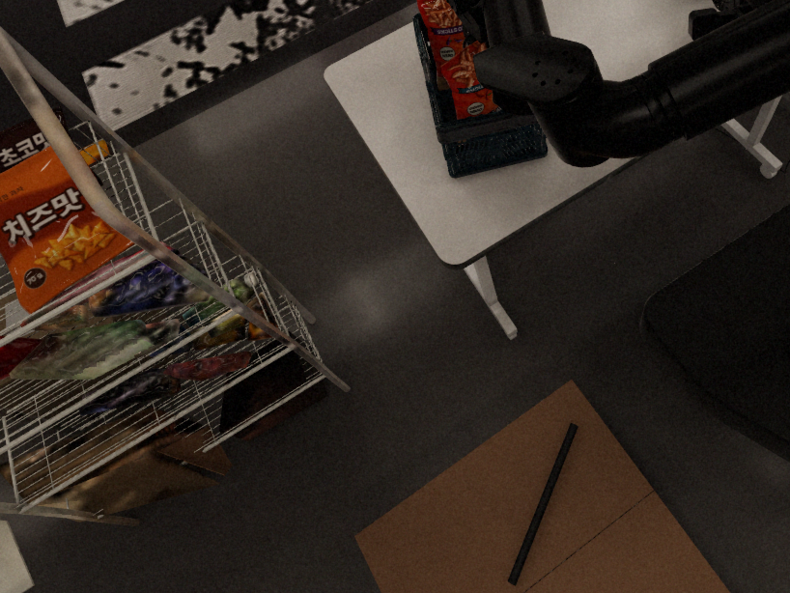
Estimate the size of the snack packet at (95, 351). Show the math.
Physical size ≈ 25.5 cm
Edge pixels: (16, 366), (151, 342)
Size in the image = √((151 − 16)² + (366 − 342)²) = 137 px
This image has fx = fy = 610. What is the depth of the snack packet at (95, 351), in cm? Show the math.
Depth = focal length × physical size / size in the image = 610 × 25.5 / 137 = 113.5 cm
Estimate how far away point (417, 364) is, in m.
1.813
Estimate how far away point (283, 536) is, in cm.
163.2
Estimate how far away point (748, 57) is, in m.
0.547
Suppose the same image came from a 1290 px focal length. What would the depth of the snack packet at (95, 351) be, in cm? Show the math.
Depth = focal length × physical size / size in the image = 1290 × 25.5 / 137 = 240.1 cm
